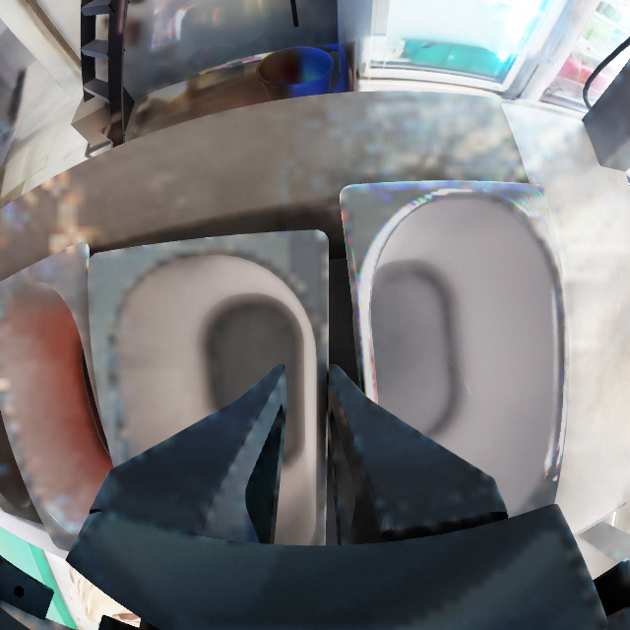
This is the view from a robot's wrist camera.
[request] Tell me if the surface at (597,236) is beyond 20 cm from the camera.
[reply] no
[request] How far back from the lens is the surface at (235,175)? (Unit: centimetres) Tell me briefly.
[reply] The camera is 11.7 cm from the surface at (235,175).
[request] distance from camera to the surface at (14,225)? (Unit: centimetres) Tell me briefly.
[reply] Close to 12.4 cm.
[request] What depth does the camera see the surface at (45,280) at? (Unit: centimetres) Tell me briefly.
[reply] Around 11.3 cm.
[request] i need the depth for the surface at (472,497)
(Unit: centimetres) Tell me briefly.
[reply] 3.3 cm or so.
[request] Roughly how much farther back than the surface at (536,225) is the surface at (453,284)? (Unit: centimetres) Tell me briefly.
[reply] 8.8 cm farther.
[request] Tell me the distance between the surface at (14,225) and the surface at (597,236). (Unit: centimetres) Tell me briefly.
[reply] I'd say 33.3 cm.
